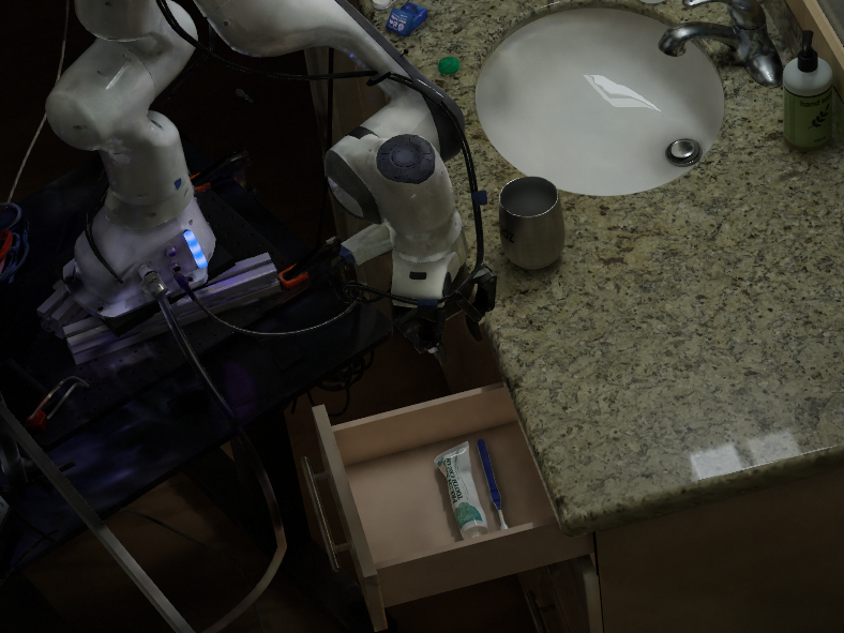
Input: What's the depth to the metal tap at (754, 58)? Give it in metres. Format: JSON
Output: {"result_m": 3.67}
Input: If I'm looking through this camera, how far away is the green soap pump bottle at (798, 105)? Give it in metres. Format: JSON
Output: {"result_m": 3.50}
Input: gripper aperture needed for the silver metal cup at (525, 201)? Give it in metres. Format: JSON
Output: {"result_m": 0.09}
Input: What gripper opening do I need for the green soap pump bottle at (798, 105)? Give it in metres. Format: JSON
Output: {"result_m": 0.07}
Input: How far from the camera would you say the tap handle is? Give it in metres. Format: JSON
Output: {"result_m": 3.63}
